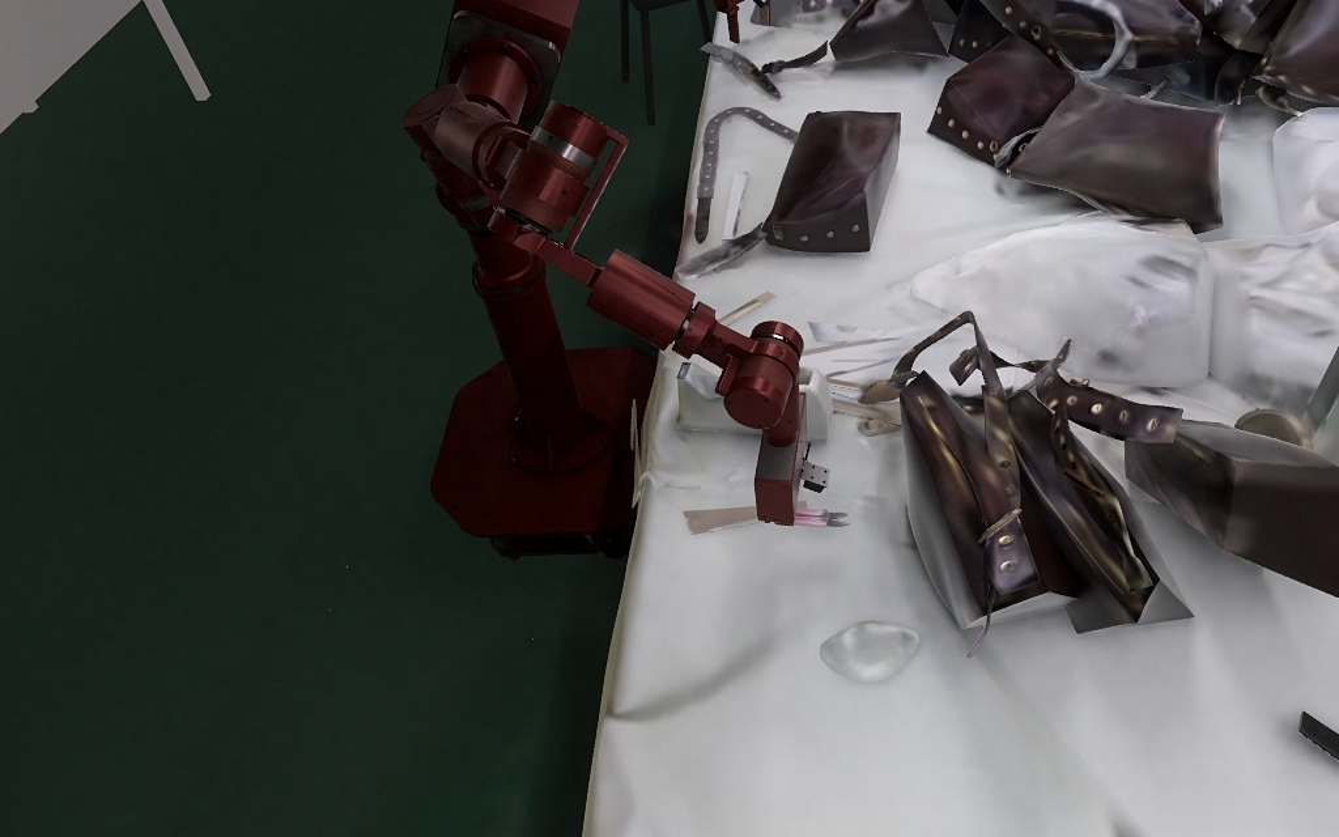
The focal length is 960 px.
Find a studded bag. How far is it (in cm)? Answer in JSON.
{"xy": [1275, 510], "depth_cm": 96.3}
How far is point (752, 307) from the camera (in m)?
1.593
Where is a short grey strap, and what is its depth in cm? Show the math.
Position in the image: (727, 251)
Edges: (678, 276), (766, 232)
Apparent size = √((766 − 678)² + (276 − 232)²) = 98 px
Real size ≈ 16.9 cm
Distance from the camera = focal length × real size ÷ apparent size = 960 × 16.9 ÷ 98 = 165.6 cm
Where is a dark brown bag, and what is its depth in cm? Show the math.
Position in the image: (1138, 141)
Edges: (1104, 212), (1132, 95)
Apparent size = √((1132 − 1104)² + (212 − 95)²) = 120 px
Real size ≈ 19.9 cm
Distance from the camera = focal length × real size ÷ apparent size = 960 × 19.9 ÷ 120 = 159.2 cm
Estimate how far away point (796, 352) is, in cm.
98.5
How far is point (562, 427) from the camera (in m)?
2.103
